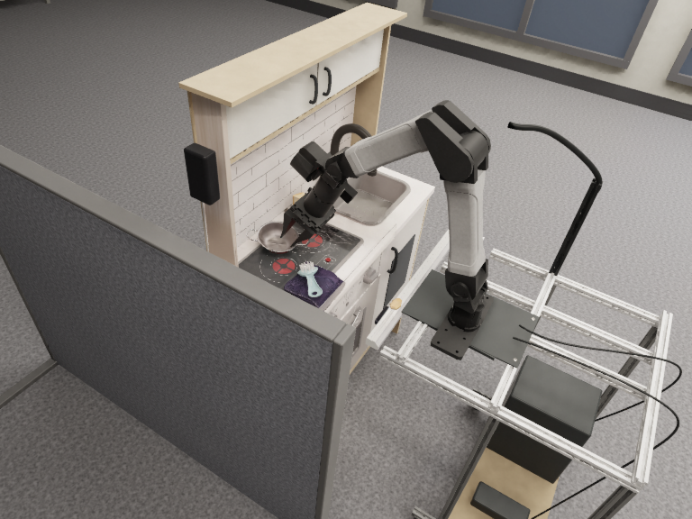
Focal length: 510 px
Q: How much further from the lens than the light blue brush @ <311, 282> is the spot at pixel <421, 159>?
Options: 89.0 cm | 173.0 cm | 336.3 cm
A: 173.0 cm
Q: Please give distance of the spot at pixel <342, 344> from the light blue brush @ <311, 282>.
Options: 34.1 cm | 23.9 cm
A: 34.1 cm
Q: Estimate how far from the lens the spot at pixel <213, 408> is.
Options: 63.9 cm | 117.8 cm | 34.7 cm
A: 117.8 cm
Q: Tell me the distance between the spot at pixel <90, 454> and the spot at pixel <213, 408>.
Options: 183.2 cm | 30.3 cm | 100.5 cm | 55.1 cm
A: 55.1 cm
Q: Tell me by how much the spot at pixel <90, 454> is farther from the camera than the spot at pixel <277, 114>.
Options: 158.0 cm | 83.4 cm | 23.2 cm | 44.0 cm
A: 44.0 cm
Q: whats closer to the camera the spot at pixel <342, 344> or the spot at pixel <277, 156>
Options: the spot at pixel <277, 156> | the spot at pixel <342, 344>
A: the spot at pixel <342, 344>
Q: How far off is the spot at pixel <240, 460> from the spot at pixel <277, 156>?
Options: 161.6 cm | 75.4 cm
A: 75.4 cm
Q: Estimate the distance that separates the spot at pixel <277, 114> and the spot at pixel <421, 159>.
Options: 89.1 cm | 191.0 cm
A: 191.0 cm
